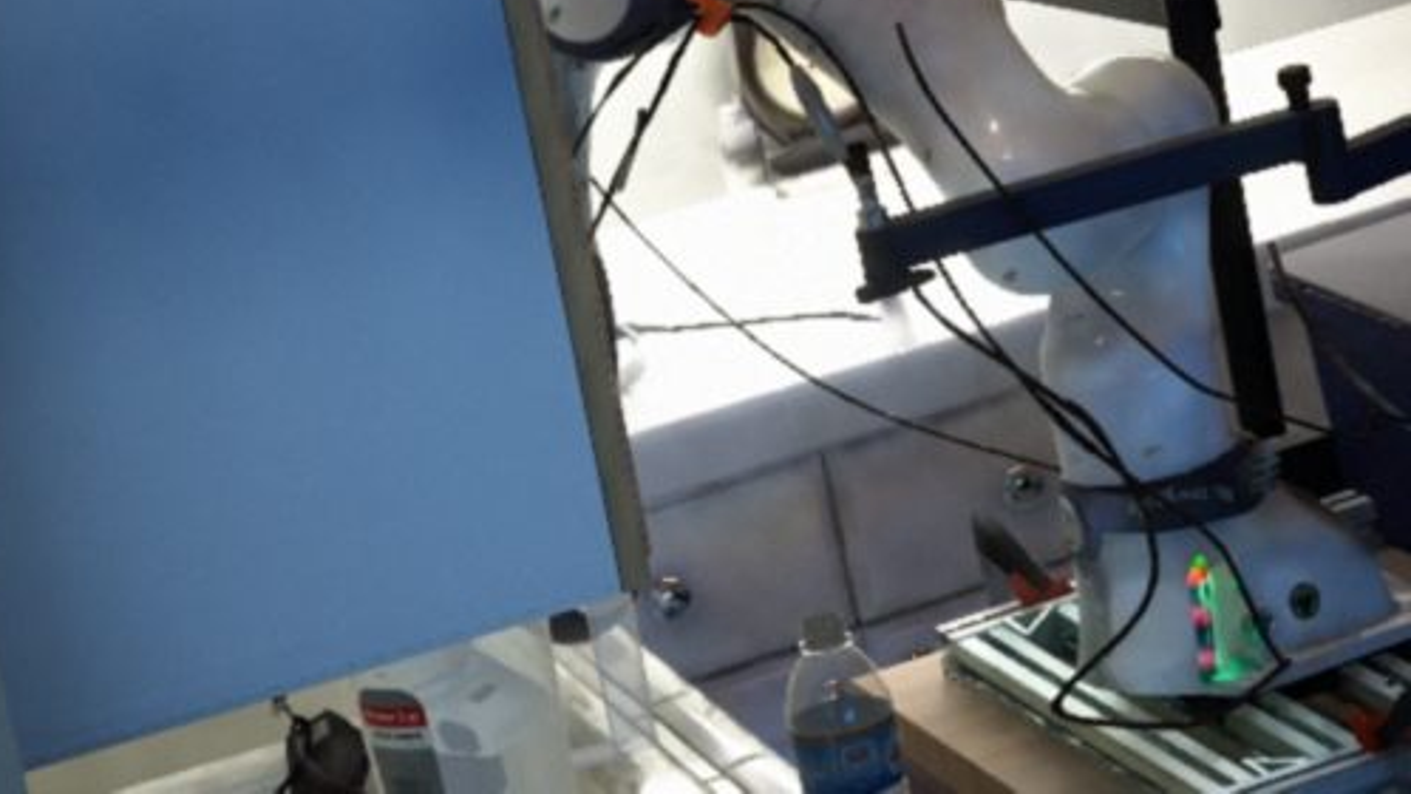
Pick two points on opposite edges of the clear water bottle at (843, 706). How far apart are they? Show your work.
True size ≈ 6.2 cm
Edge pixels: (785, 718), (889, 697)
Size in pixels = √((889 − 785)² + (718 − 697)²) = 106 px
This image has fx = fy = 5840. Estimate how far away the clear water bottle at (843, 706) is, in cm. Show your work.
Depth = focal length × true size / size in pixels = 5840 × 6.2 / 106 = 341.6 cm
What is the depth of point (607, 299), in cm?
377.8
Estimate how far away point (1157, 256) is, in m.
3.702
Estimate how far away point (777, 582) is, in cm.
456.4
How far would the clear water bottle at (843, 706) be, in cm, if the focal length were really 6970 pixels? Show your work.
Depth = focal length × true size / size in pixels = 6970 × 6.2 / 106 = 407.7 cm
